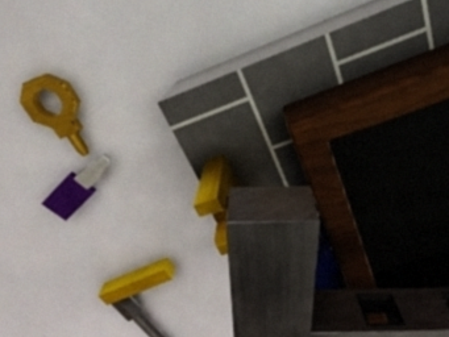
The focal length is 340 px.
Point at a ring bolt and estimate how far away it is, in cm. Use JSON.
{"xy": [29, 98], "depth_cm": 16.9}
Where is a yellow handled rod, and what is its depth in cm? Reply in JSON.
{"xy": [117, 288], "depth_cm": 21.6}
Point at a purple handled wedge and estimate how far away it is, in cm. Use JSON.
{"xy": [73, 195], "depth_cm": 19.4}
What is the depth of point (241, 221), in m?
0.07
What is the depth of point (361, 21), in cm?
12.4
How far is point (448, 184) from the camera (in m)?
0.19
